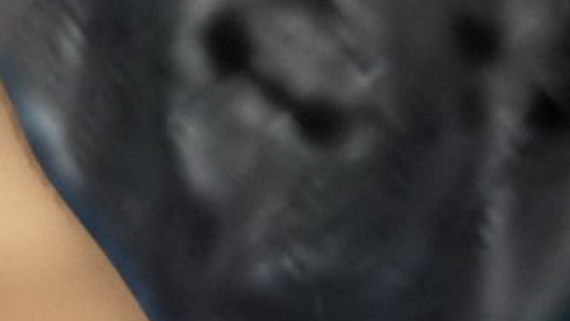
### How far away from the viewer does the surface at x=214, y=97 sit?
4.2 in

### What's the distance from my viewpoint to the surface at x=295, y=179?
4.1 in

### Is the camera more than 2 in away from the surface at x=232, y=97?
Yes

